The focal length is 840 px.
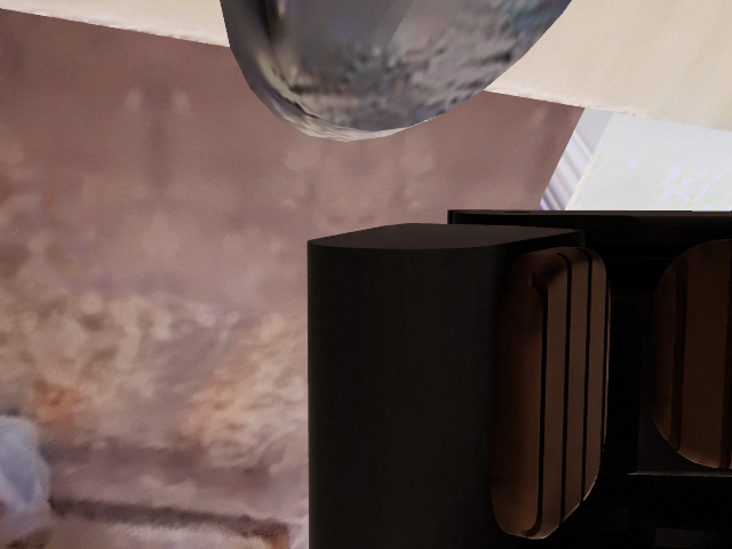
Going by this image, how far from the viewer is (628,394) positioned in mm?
68

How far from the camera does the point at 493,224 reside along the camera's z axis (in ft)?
0.23

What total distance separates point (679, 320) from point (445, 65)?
0.336 feet

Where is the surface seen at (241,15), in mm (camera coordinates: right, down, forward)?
(-22, -47, 153)

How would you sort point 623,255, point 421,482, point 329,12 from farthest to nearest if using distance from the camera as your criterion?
point 329,12 > point 623,255 > point 421,482

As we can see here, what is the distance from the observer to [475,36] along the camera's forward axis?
6.06 inches

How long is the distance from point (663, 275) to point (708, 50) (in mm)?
311

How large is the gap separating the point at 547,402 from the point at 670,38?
0.32m

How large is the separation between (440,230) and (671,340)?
0.02 m

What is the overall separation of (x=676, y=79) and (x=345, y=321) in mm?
337

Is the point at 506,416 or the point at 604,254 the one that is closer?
the point at 506,416

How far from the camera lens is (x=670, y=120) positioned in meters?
0.36

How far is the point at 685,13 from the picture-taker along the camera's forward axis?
32.7 cm

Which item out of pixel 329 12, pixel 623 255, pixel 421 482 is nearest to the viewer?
pixel 421 482

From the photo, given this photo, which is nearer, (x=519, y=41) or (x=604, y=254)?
(x=604, y=254)

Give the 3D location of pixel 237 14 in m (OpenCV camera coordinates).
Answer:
(-0.023, -0.047, 0.154)

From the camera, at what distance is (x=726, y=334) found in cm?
6.4

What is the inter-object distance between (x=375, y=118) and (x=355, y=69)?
0.039ft

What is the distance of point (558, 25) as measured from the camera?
0.32 m

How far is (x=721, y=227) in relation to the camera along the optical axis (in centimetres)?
6.5

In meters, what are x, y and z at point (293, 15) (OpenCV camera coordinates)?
(-0.013, -0.045, 0.146)

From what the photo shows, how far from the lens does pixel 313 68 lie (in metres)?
0.15
